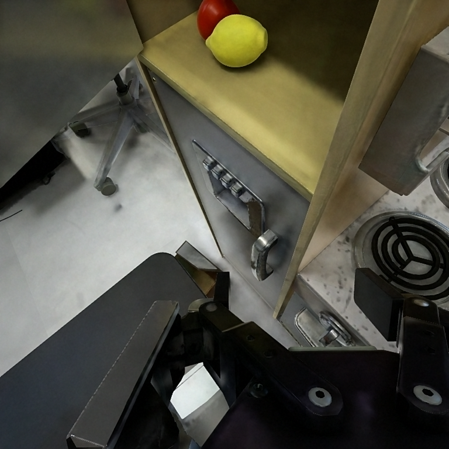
Along the approach vector, what's the offset from the TCP to the yellow lemon? Tell me briefly. Roughly 11.3 centimeters ahead of the tips.
I need to center on the shiny metal fixture seen at (332, 330). Shift left or right? Tell me briefly. Should be right.
Left of the end effector or right of it, where's the yellow lemon? Tell me briefly. My answer: left.
Looking down the gripper's axis, how far ahead of the tips is the shiny metal fixture seen at (332, 330)? Tell me briefly. About 15.4 centimeters along the axis.
If I wanted my jaws lined up with the surface at (224, 228), how far would I slide sideways? Tell me briefly. Approximately 5.2 centimeters left.
Work out how far left or right the surface at (84, 346) is from the claw. Tell me briefly. 14.4 centimeters left, more or less.
